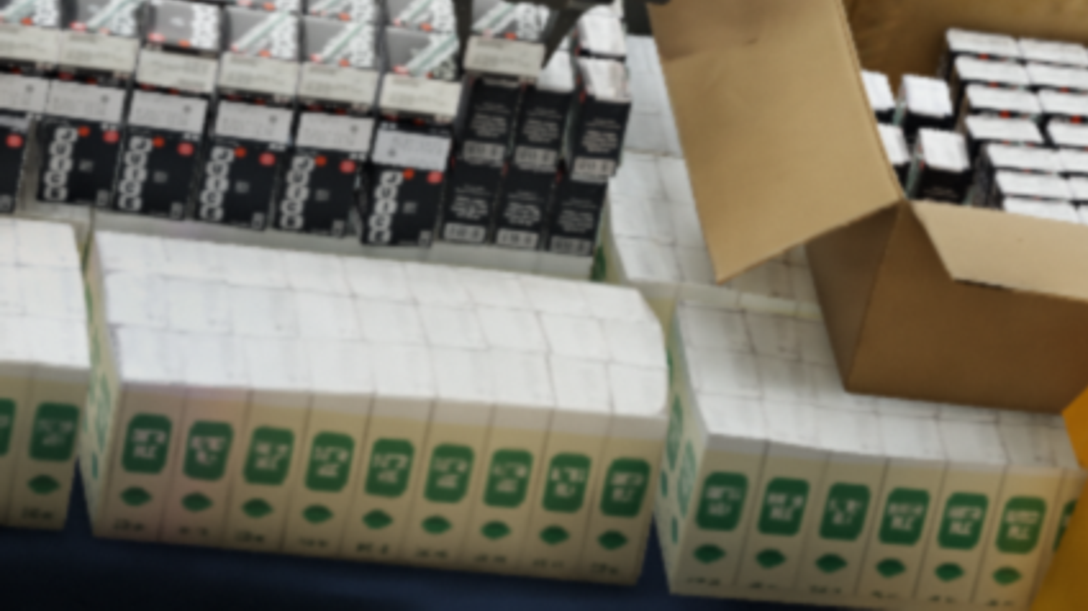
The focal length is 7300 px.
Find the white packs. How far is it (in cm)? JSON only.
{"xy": [375, 365], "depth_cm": 460.3}
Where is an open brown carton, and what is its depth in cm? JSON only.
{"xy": [953, 275], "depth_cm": 454.6}
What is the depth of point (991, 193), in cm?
487.9
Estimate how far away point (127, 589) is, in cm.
455.9
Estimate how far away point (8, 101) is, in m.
4.644
